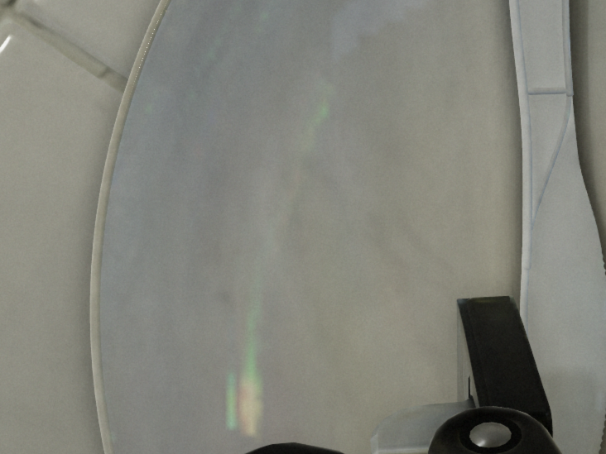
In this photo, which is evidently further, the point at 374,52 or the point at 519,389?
the point at 374,52

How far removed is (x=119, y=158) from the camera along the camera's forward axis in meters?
0.20

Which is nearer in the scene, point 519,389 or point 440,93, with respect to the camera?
point 519,389

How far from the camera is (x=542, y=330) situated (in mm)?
208

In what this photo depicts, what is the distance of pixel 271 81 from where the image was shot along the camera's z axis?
0.21m

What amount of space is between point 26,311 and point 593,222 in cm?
10.0

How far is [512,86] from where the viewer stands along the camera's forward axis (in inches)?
8.50

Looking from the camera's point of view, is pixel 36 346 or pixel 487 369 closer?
pixel 487 369

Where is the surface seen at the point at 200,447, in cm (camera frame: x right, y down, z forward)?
(-1.6, 3.5, 20.2)

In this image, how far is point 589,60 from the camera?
0.710 feet

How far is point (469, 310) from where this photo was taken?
0.16 meters

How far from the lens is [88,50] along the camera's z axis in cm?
23.0

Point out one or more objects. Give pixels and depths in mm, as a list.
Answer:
- white utensil [557, 333]: 208 mm

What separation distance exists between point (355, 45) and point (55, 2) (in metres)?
0.06

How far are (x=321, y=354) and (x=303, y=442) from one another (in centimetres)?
1.4

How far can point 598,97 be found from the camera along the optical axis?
21.7 cm

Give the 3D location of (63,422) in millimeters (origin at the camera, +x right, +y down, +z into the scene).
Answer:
(-42, 34, 228)

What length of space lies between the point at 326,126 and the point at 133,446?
6.0 centimetres
